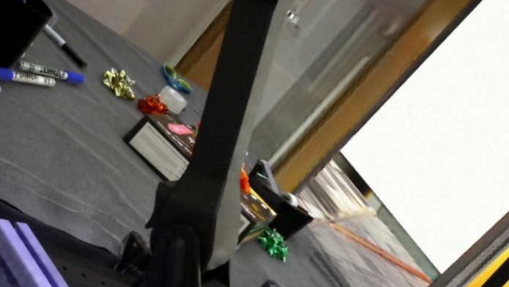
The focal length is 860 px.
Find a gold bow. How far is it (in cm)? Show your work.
Location: (116, 79)
Edge pixels: (107, 70), (134, 97)
Apparent size = sqrt((134 - 107)^2 + (97 - 70)^2) = 38 px
Real size ≈ 7.0 cm
Distance = focal length * real size / apparent size = 860 * 7.0 / 38 = 158.4 cm
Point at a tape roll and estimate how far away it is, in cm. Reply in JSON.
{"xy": [173, 102], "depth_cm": 166.7}
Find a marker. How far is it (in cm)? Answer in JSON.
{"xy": [20, 65], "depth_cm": 123.9}
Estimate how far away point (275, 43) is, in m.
0.711
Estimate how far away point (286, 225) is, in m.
1.529
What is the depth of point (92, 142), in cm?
123.5
